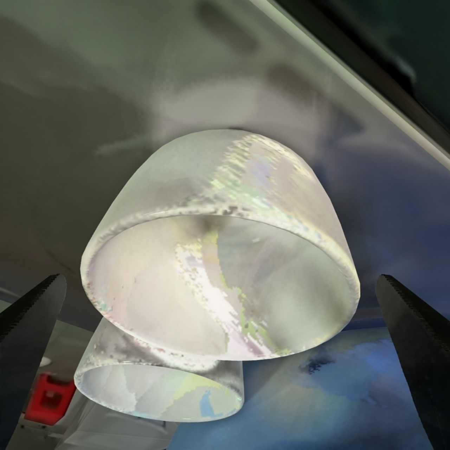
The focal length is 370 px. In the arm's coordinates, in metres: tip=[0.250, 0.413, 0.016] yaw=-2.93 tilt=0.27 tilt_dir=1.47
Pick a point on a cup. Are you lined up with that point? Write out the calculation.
Cup: at (169, 248)
Where the gripper would land: (228, 197)
Gap right in the picture ≈ -0.020 m
Gap up in the picture ≈ -0.015 m
Picture right, in the arm's axes = (cos(yaw), sin(yaw)) = (cos(-2.93), sin(-2.93)) = (-0.978, -0.210)
Picture up, in the arm's axes = (-sin(yaw), cos(yaw)) = (0.210, -0.978)
Move = gap right · picture right + gap up · picture up = -0.020 · (-0.978, -0.210) + (-0.015) · (0.210, -0.978) = (0.016, 0.019) m
Target = tip + move = (0.250, 0.413) + (0.016, 0.019) = (0.266, 0.432) m
Distance to move = √(0.016² + 0.019²) = 0.025 m
Lined up (within 0.02 m)? 0.025 ≥ 0.02, so no
